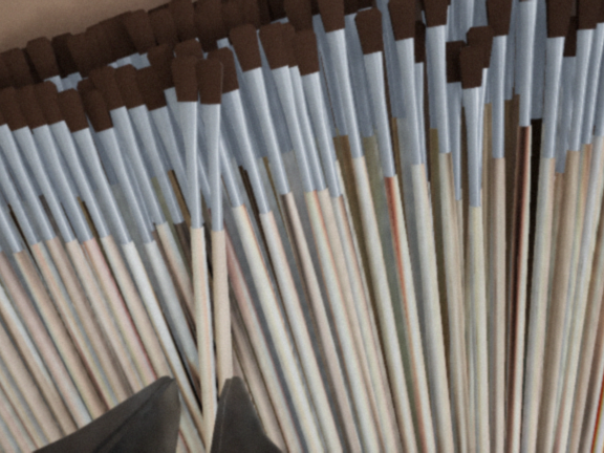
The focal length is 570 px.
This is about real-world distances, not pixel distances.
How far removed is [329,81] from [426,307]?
0.222ft

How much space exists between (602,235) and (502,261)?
0.117 ft

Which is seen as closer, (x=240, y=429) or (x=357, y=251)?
(x=240, y=429)

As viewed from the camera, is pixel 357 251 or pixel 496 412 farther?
pixel 496 412

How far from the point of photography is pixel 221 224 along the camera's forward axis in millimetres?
140

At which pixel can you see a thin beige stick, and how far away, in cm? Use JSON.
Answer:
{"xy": [203, 328], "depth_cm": 14.9}

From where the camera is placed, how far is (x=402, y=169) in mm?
156

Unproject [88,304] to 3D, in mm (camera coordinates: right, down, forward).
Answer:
(-59, 22, 153)

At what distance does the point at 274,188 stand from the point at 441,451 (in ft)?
0.316

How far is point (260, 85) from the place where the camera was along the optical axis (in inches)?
5.27

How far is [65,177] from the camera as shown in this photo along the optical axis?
14.1 cm

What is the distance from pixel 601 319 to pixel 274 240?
111 millimetres

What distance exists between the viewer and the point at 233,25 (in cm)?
13.8

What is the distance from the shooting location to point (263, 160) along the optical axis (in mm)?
152

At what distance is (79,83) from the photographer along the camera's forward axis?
5.38 inches

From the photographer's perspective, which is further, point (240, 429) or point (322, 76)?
point (322, 76)

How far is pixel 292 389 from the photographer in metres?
0.157

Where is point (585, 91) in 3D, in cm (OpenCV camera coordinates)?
(7.4, -3.5, 15.4)
